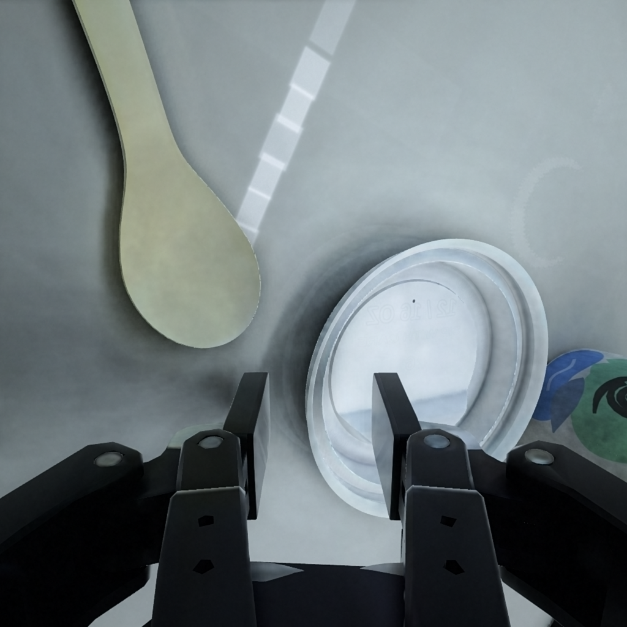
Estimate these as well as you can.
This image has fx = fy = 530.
The Euclidean distance from the surface at (340, 383) to the cream utensil located at (161, 210) measures 7.8 cm.
The surface at (409, 447) appears at a camera distance of 10.4 cm.
Of the cream utensil located at (161, 210) and the surface at (340, 383), the more distant from the viewpoint is the surface at (340, 383).
The surface at (177, 168) is at a depth of 13.1 cm.
